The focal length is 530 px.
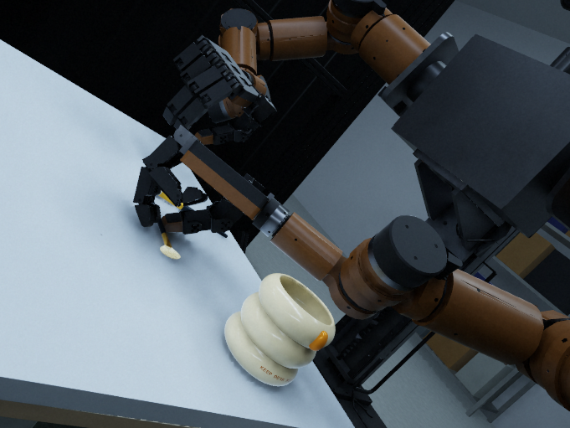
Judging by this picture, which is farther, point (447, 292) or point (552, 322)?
point (552, 322)

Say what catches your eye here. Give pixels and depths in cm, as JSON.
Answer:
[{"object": "cream ribbed container", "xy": [274, 322], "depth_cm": 58.6}]

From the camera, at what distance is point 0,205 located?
0.505 metres

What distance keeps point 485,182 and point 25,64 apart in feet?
2.913

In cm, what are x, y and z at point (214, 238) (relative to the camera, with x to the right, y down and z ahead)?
(-12.1, 4.2, 89.4)

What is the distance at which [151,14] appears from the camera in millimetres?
1880

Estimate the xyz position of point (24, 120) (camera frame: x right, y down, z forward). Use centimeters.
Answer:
(-37.2, -13.4, 71.7)

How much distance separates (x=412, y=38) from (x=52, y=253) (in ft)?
3.420

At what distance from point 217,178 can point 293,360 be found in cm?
23.1

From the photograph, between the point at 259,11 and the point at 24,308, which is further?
the point at 259,11

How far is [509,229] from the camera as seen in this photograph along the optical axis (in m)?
1.218

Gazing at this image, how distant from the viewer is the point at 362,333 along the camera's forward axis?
136.5 cm

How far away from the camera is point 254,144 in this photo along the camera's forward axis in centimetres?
247.4

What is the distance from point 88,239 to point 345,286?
31.6cm

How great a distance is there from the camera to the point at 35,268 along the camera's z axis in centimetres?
46.7

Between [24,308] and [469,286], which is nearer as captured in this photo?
[24,308]

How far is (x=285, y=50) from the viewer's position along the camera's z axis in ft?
4.583

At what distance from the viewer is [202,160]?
0.639 metres
